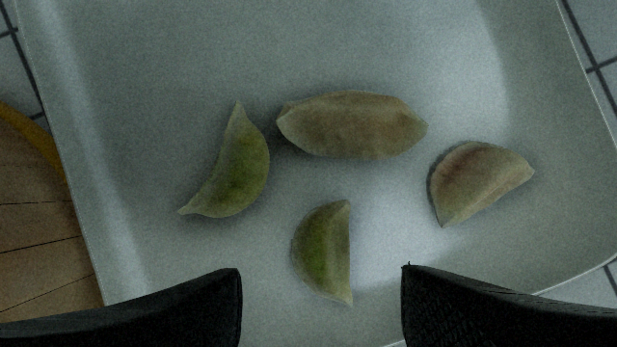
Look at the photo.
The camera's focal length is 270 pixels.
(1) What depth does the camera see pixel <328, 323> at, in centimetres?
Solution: ~12.9cm
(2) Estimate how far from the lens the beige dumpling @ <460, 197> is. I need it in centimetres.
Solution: ~11.9cm
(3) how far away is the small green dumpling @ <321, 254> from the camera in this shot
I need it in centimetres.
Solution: ~11.7cm
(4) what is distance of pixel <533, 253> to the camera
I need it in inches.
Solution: ~4.8in
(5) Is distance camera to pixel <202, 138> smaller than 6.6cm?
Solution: no
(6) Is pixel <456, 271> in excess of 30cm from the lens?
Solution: no
